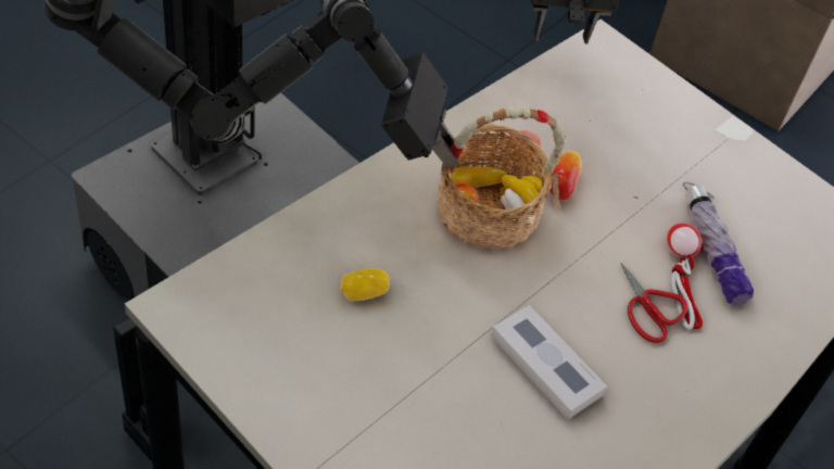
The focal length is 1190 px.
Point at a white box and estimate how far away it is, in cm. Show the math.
Pixel: (568, 381)
Endpoints: (507, 318), (589, 404)
Apparent span = √((589 - 507)² + (404 - 318)²) = 119 px
True span ≈ 19.1 cm
Depth = focal length × true span / apparent span = 1190 × 19.1 / 119 = 191.0 cm
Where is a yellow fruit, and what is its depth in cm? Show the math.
Pixel: (371, 277)
Endpoints: (339, 289), (389, 279)
Apparent span = √((389 - 339)² + (289 - 279)²) = 51 px
True span ≈ 8.2 cm
Depth = focal length × true span / apparent span = 1190 × 8.2 / 51 = 191.3 cm
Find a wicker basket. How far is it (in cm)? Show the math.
Pixel: (474, 227)
Endpoints: (441, 173), (558, 181)
Apparent span = √((558 - 441)² + (181 - 173)²) = 117 px
True span ≈ 20.5 cm
Depth = focal length × true span / apparent span = 1190 × 20.5 / 117 = 208.5 cm
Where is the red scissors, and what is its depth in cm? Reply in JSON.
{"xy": [641, 299], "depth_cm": 200.2}
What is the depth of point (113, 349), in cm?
276.3
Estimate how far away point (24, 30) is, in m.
3.404
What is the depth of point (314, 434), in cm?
178.2
